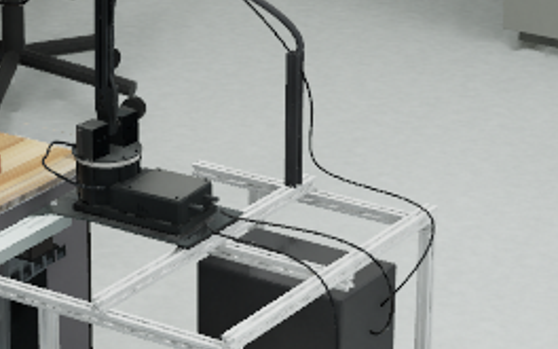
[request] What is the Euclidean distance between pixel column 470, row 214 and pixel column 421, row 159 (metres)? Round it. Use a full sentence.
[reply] The direct distance between pixel column 470, row 214 and pixel column 421, row 159 works out to 0.3 m.
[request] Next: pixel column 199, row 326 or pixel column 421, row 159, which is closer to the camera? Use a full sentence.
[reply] Of pixel column 199, row 326 and pixel column 421, row 159, the lower depth value goes to pixel column 199, row 326.
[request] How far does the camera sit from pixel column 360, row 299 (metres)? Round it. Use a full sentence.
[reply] The distance between the lens and pixel column 360, row 299 is 3.3 m.
